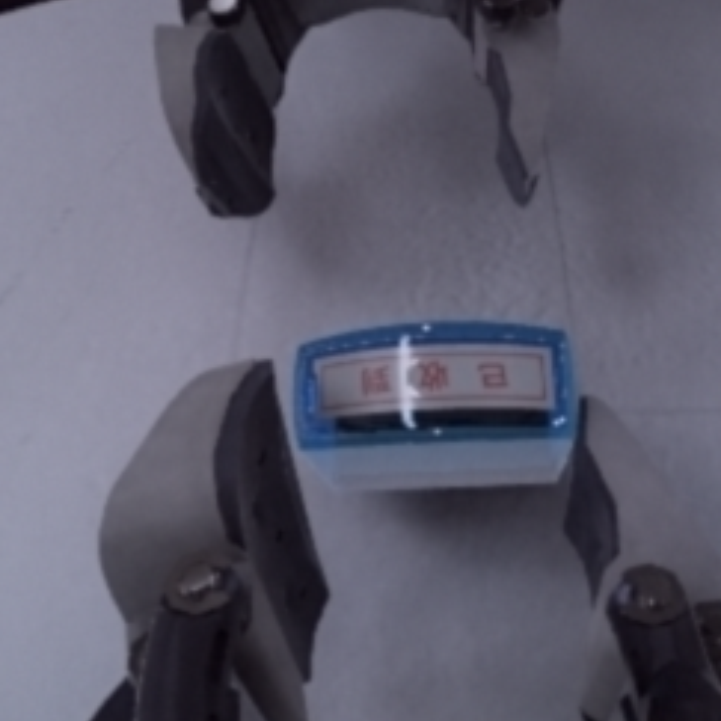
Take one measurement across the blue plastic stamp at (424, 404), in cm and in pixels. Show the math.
Physical span ≈ 4.5 cm
Endpoints: (291, 409), (575, 399)
Span in the image = √((575 - 291)² + (409 - 399)²) = 284 px
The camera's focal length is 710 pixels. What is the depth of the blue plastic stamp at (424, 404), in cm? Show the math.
Distance from the camera = focal length · physical span / span in the image = 710 · 4.5 / 284 = 11.2 cm
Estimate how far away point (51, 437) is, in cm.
17.8
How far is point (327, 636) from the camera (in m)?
0.154
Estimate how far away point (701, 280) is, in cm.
19.2
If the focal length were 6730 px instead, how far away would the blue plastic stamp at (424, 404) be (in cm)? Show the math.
Distance from the camera = focal length · physical span / span in the image = 6730 · 4.5 / 284 = 106.6 cm
